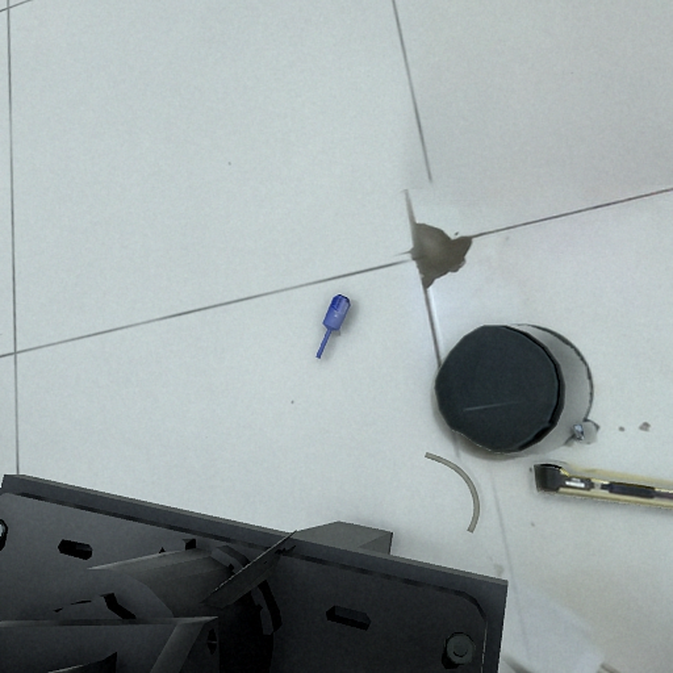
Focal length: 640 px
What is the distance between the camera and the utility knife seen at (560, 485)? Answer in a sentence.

The camera is separated from the utility knife seen at (560, 485) by 468 mm.

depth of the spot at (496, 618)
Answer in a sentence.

The distance between the lens and the spot at (496, 618) is 212 mm.

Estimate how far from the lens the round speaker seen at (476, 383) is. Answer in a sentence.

The camera sees the round speaker seen at (476, 383) at a depth of 465 mm.

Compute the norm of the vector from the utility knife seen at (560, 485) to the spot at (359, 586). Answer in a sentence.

In the real scene, the utility knife seen at (560, 485) and the spot at (359, 586) are separated by 298 mm, point to point.

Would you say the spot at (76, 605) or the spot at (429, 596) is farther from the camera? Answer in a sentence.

Of the spot at (76, 605) and the spot at (429, 596), the one farther from the camera is the spot at (429, 596).

